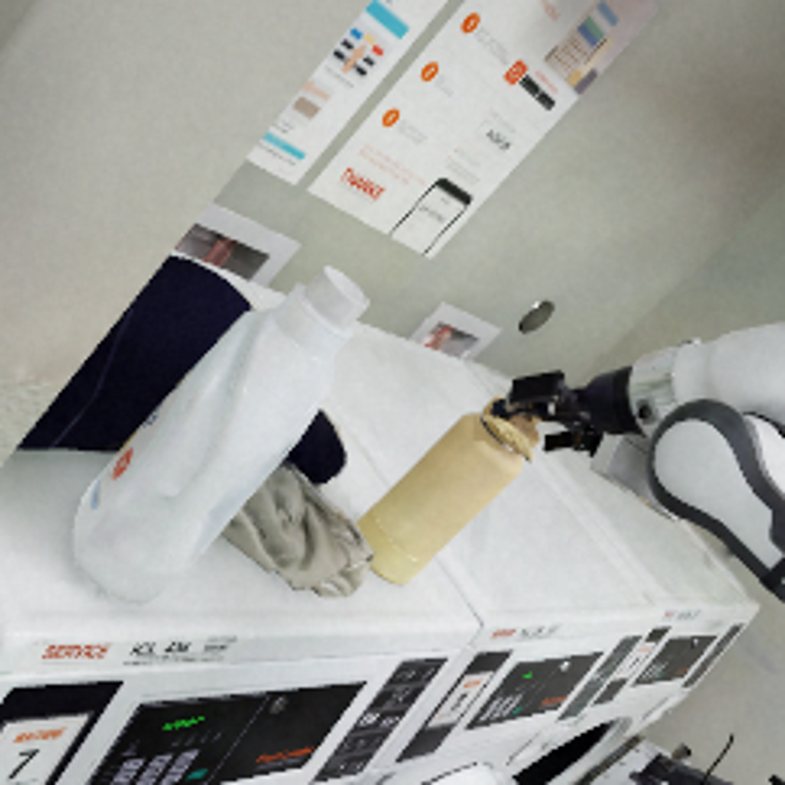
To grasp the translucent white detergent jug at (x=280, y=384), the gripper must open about 10.2 cm.
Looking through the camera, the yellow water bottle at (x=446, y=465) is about 113.5 cm away.
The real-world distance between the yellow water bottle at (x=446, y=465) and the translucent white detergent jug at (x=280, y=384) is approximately 39.2 cm.
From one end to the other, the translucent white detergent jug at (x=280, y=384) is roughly 27.4 cm.
